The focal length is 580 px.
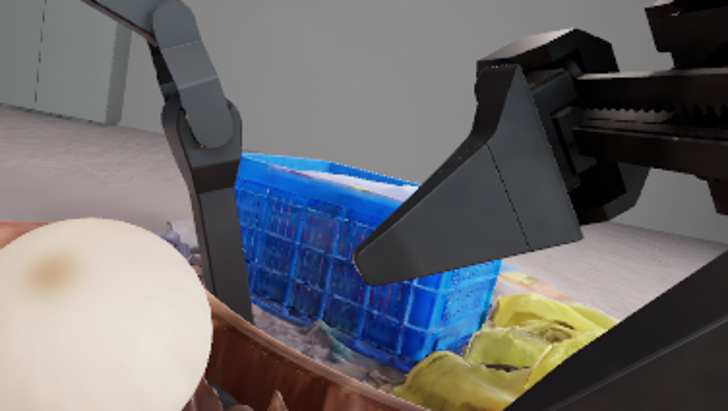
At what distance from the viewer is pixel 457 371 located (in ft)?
2.738

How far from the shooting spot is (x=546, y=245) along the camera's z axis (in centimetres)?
18.3

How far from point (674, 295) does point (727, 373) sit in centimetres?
1.1

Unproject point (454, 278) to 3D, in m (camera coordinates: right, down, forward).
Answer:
(0.149, 0.124, 0.968)

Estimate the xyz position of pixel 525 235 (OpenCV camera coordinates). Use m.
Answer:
(0.050, 0.010, 0.180)

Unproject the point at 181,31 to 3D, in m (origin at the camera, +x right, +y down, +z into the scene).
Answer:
(-0.150, -0.140, 0.479)

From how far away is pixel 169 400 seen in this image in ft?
0.614

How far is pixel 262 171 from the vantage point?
3.670 feet

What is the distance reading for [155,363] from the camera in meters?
0.179

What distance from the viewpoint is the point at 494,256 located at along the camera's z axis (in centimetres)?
17.7

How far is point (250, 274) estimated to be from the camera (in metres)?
1.149

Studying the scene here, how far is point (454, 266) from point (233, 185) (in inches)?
15.39

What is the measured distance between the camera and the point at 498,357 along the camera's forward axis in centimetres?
95.4

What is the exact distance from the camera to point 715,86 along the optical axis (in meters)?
0.130

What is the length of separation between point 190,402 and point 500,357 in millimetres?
794
